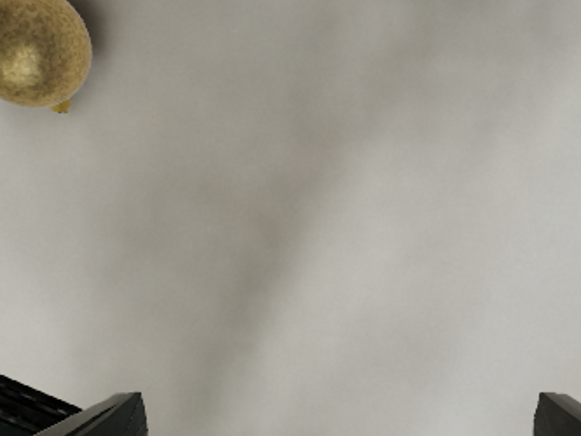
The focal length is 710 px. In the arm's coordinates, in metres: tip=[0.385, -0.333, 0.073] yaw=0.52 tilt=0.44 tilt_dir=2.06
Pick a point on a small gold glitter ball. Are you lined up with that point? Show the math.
Small gold glitter ball: at (32, 44)
Where the gripper would land: (338, 204)
Offset right in the image ≈ -0.093 m
Offset up in the image ≈ 0.061 m
Image right, in the arm's axes = (cos(yaw), sin(yaw)) = (cos(0.52), sin(0.52)) = (0.868, 0.497)
Image up, in the arm's axes = (-sin(yaw), cos(yaw)) = (-0.497, 0.868)
Move = offset right · image right + offset up · image up = -0.093 · (0.868, 0.497) + 0.061 · (-0.497, 0.868) = (-0.111, 0.007) m
Target = tip + move = (0.385, -0.333) + (-0.111, 0.007) = (0.274, -0.326) m
Length of the move = √((-0.111)² + 0.007²) = 0.111 m
Lined up (within 0.02 m)? 0.111 ≥ 0.02, so no
